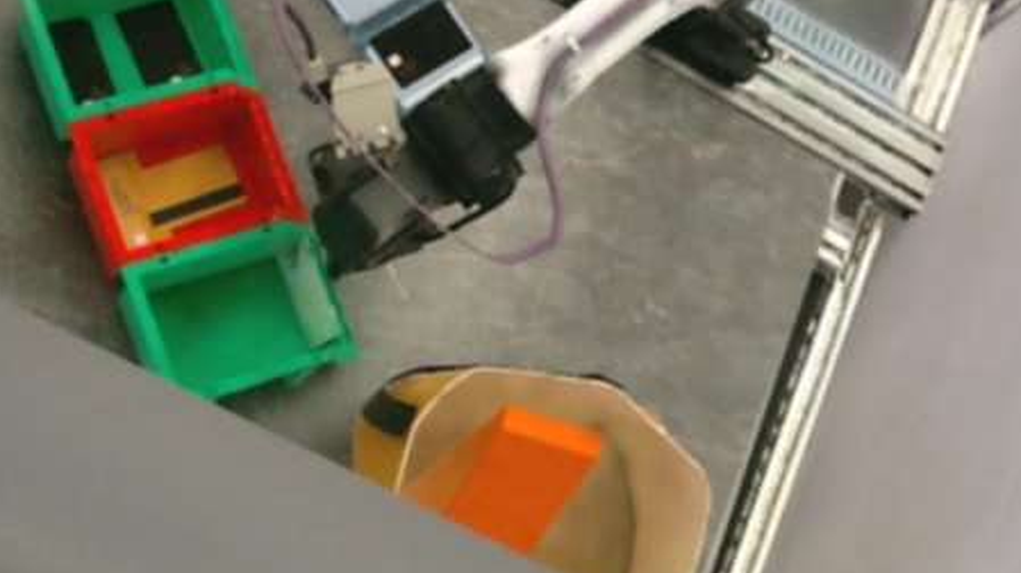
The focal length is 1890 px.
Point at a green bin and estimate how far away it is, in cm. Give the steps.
Location: (221, 310)
Edge pixels: (134, 346), (334, 289)
Span in pixels = √((334 − 134)² + (346 − 289)²) = 208 px
True span ≈ 17.3 cm
Depth = focal length × true span ÷ span in pixels = 1890 × 17.3 ÷ 208 = 157.2 cm
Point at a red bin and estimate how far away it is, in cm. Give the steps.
Location: (230, 101)
Edge pixels: (82, 201), (281, 149)
Span in pixels = √((281 − 82)² + (201 − 149)²) = 206 px
True span ≈ 17.3 cm
Depth = focal length × true span ÷ span in pixels = 1890 × 17.3 ÷ 206 = 158.7 cm
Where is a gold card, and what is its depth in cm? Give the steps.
Location: (180, 201)
Edge pixels: (143, 203), (236, 172)
Span in pixels = √((236 − 143)² + (203 − 172)²) = 98 px
True span ≈ 8.5 cm
Depth = focal length × true span ÷ span in pixels = 1890 × 8.5 ÷ 98 = 163.9 cm
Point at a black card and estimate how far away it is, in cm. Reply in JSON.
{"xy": [426, 37], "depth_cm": 168.8}
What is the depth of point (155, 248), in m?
1.48
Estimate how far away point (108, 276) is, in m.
1.54
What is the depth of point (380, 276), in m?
1.63
